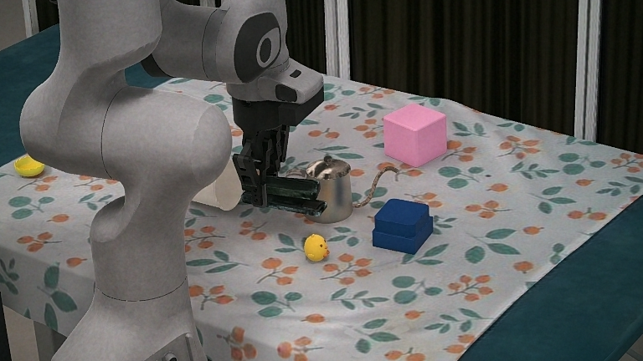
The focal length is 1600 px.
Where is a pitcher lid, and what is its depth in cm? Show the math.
Pixel: (338, 166)
Edges: (306, 167), (350, 167)
Size in pixels = 350 − 306 = 44 px
Real size ≈ 6.5 cm
Depth = focal length × real size ÷ size in pixels = 1600 × 6.5 ÷ 44 = 236.4 cm
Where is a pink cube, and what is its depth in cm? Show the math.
Pixel: (417, 145)
Edges: (384, 136), (446, 134)
Size in pixels = √((446 − 384)² + (136 − 134)²) = 62 px
Real size ≈ 9.6 cm
Depth = focal length × real size ÷ size in pixels = 1600 × 9.6 ÷ 62 = 247.7 cm
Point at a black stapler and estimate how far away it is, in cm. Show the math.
Pixel: (279, 196)
Edges: (294, 212), (297, 178)
Size in pixels = √((297 − 294)² + (212 − 178)²) = 34 px
Real size ≈ 4.8 cm
Depth = focal length × real size ÷ size in pixels = 1600 × 4.8 ÷ 34 = 225.9 cm
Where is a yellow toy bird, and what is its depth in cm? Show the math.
Pixel: (311, 249)
Edges: (311, 235), (319, 259)
Size in pixels = √((319 − 311)² + (259 − 235)²) = 25 px
Real size ≈ 3.6 cm
Depth = focal length × real size ÷ size in pixels = 1600 × 3.6 ÷ 25 = 230.4 cm
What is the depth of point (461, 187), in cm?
241.6
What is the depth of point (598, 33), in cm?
283.1
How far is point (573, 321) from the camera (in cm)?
208.3
